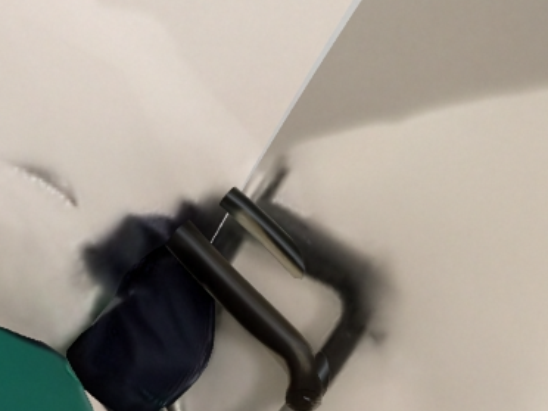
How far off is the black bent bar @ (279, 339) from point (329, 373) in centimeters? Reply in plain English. Straight line: 4.8 cm.
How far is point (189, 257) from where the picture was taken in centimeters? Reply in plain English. Roughly 31.1 cm from the viewpoint.
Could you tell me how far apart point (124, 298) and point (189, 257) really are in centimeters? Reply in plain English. Just about 8.7 cm.
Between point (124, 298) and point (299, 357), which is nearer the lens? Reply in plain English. That would be point (299, 357).
